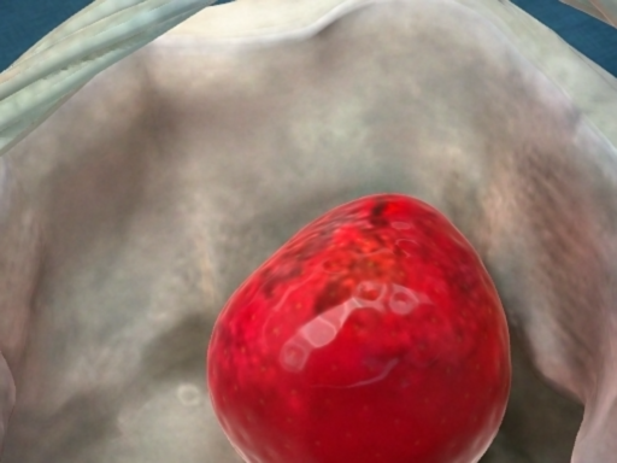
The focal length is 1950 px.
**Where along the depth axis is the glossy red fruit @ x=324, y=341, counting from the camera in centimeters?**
45.9 cm

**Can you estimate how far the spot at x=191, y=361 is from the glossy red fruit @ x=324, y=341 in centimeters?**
8.8 cm

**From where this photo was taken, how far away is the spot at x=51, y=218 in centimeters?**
48.9 cm

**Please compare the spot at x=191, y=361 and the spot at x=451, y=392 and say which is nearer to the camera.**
The spot at x=451, y=392

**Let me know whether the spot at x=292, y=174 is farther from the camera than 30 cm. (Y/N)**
Y

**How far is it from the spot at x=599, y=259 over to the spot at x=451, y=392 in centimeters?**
5.0 cm

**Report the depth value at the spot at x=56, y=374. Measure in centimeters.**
50.2 cm

